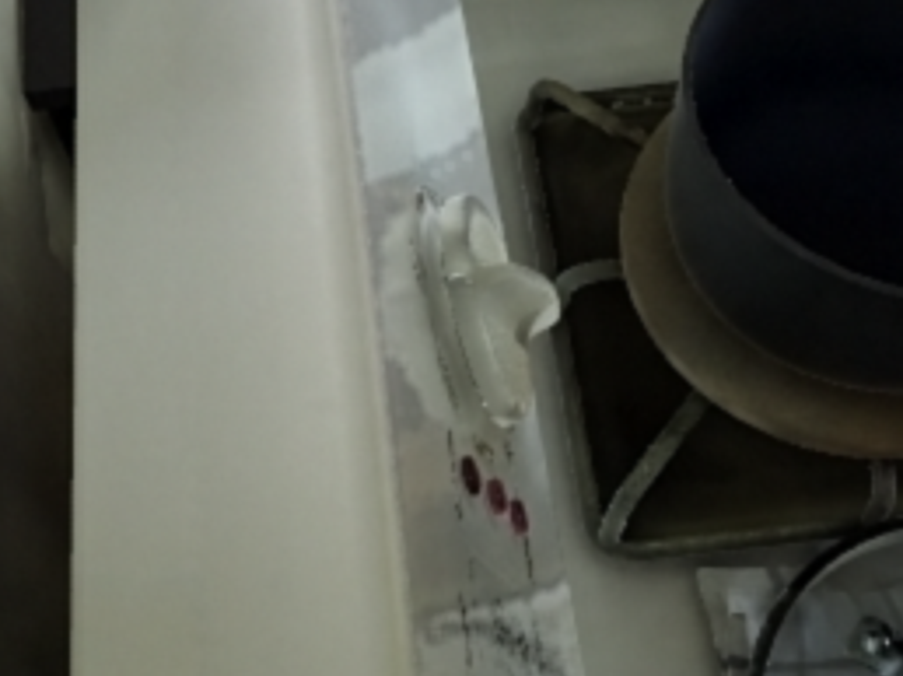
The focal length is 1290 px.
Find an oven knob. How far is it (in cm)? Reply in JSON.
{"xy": [491, 352], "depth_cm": 28.5}
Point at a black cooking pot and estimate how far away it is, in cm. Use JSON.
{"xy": [852, 110], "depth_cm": 53.2}
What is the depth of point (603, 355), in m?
0.55
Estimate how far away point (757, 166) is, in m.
0.52
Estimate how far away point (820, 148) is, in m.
0.52
